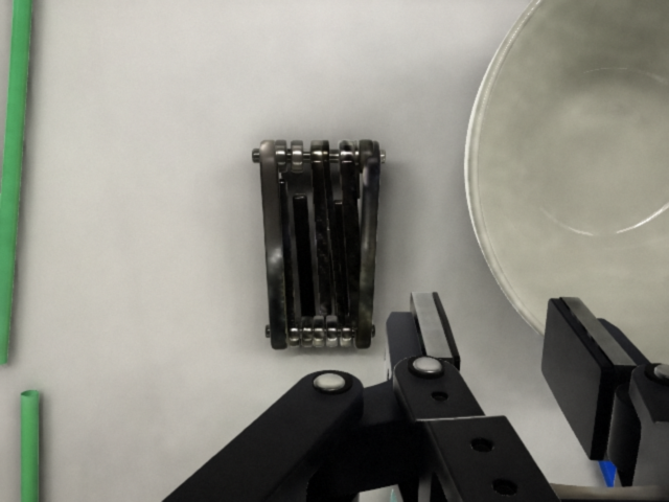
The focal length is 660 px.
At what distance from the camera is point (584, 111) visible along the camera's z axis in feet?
0.919

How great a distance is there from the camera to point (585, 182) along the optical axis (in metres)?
0.284

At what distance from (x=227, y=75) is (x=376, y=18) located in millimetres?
68

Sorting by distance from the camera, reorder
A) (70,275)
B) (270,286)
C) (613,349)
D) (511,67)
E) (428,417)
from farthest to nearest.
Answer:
(70,275), (270,286), (511,67), (613,349), (428,417)

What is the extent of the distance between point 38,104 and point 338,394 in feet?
0.739

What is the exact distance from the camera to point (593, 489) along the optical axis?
92mm

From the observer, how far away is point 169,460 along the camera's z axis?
1.003ft

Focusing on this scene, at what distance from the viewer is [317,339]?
275 mm

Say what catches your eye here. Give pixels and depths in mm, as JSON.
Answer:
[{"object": "green stick", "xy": [27, 473], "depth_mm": 296}]

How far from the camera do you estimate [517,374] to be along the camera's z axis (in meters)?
0.306

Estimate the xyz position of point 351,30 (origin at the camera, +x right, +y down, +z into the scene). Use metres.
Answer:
(0.007, -0.093, 0.279)

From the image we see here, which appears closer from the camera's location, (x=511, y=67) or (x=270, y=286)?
(x=511, y=67)

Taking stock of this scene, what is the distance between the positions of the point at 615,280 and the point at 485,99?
118mm

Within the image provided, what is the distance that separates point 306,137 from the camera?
28.5cm

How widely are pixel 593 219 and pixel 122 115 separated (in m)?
0.209

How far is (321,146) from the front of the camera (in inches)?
10.17

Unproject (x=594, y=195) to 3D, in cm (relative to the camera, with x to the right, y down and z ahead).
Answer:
(11.3, -2.4, 28.5)

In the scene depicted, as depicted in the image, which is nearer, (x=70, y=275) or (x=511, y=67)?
(x=511, y=67)
